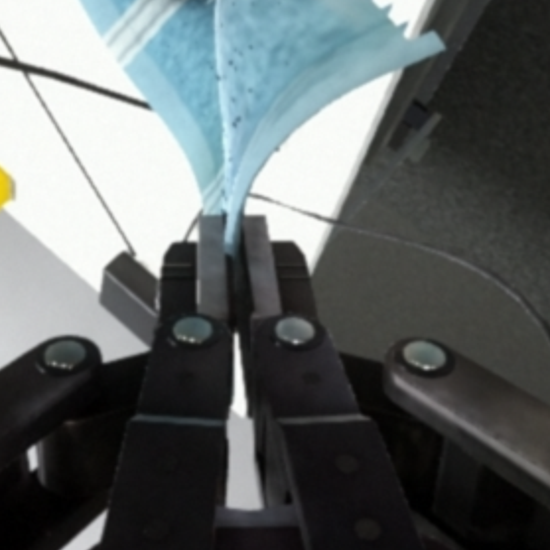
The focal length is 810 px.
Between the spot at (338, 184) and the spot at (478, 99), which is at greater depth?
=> The spot at (478, 99)
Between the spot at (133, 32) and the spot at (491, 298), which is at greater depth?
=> The spot at (491, 298)
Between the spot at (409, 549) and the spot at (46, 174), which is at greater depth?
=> The spot at (46, 174)
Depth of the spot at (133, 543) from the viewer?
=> Approx. 0.09 meters
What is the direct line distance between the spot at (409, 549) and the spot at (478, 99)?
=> Approx. 1.60 meters
